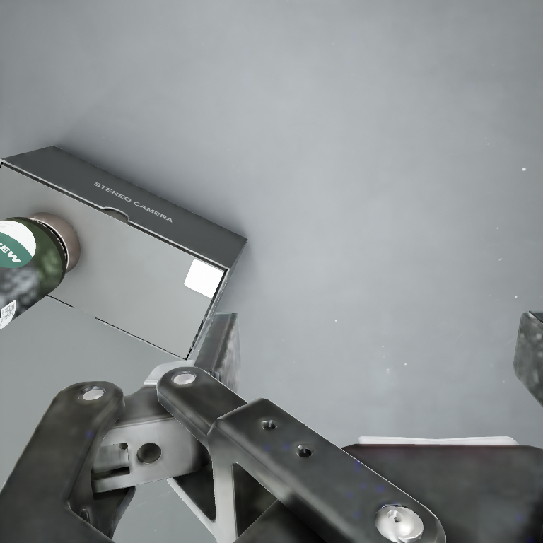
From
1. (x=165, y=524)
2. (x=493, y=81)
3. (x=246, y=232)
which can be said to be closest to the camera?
(x=493, y=81)

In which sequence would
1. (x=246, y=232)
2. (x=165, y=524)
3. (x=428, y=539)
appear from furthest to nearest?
(x=165, y=524) > (x=246, y=232) > (x=428, y=539)

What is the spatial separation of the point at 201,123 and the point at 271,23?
0.098m

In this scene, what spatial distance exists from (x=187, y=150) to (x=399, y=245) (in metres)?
0.207

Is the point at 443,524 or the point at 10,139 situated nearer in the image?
the point at 443,524

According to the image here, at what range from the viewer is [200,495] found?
0.104m

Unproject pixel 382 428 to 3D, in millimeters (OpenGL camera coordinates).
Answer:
(117, -166, -514)

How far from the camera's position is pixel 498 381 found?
1.546 ft

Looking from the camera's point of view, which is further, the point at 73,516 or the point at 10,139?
the point at 10,139

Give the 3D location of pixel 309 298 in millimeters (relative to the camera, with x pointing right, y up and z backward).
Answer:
(36, -26, -469)

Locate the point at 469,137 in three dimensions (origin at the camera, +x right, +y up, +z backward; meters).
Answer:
(0.160, 0.108, -0.392)

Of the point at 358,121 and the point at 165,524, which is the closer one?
the point at 358,121

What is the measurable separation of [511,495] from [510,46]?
1.244 ft

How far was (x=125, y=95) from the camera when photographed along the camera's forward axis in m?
0.423

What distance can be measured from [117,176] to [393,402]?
1.153ft

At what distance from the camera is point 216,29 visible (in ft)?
1.283

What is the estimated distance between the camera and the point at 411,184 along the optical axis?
16.27 inches

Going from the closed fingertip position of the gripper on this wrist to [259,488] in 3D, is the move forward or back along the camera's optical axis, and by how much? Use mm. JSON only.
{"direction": "back", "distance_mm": 73}

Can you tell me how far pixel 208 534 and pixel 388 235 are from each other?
0.448 m

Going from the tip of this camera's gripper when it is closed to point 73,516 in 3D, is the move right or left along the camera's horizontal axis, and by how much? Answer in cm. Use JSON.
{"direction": "left", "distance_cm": 6.2}

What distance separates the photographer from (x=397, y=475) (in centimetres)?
8.1

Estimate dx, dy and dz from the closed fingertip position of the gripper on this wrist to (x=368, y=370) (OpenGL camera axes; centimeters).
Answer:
(6.4, -8.3, -32.5)

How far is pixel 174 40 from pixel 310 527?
16.07 inches

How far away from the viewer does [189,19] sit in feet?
1.284

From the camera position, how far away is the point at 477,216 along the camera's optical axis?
0.415 meters

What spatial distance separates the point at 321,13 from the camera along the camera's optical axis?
375 millimetres

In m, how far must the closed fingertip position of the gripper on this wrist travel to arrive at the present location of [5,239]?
0.268
